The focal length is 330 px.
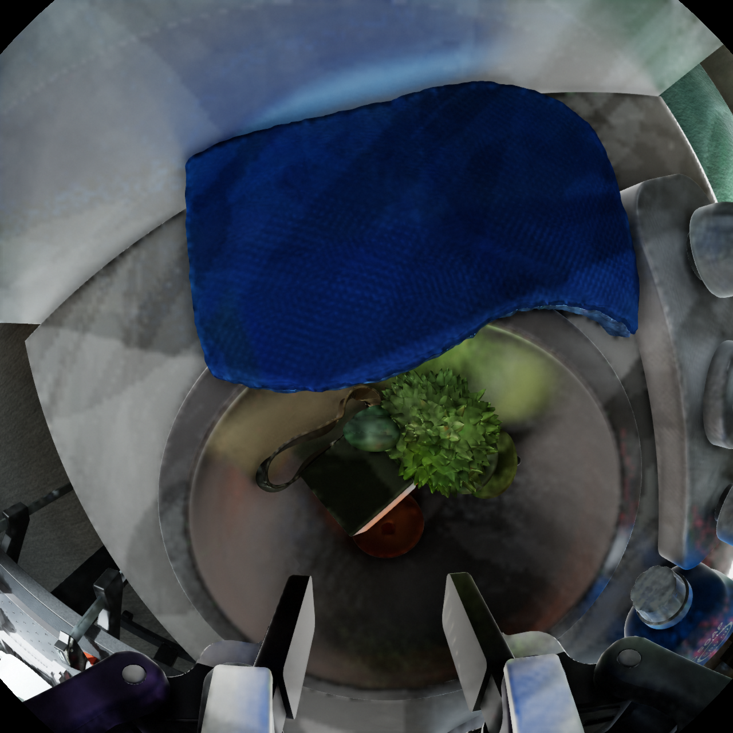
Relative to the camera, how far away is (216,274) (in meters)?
0.064

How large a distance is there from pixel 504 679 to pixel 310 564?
111 millimetres

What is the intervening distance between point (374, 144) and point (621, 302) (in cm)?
7.2

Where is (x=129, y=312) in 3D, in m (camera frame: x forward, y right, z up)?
(0.080, -0.071, 0.016)

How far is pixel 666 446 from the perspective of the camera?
7.8 centimetres

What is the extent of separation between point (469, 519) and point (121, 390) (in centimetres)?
15.3

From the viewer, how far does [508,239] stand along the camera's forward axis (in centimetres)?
6.5

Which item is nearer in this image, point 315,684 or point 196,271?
point 196,271

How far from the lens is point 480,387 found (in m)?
0.123

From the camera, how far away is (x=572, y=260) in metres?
0.066

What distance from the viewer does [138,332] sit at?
3.17 inches

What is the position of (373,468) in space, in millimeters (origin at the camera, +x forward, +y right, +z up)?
(110, 2, -35)

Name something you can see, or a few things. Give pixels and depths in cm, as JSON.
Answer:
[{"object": "brown wavy strip", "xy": [371, 398], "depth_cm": 12.4}]

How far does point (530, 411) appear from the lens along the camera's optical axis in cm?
11.6

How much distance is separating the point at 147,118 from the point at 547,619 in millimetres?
196

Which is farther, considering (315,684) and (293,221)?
(315,684)

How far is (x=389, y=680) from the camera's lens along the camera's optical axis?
9.3 cm
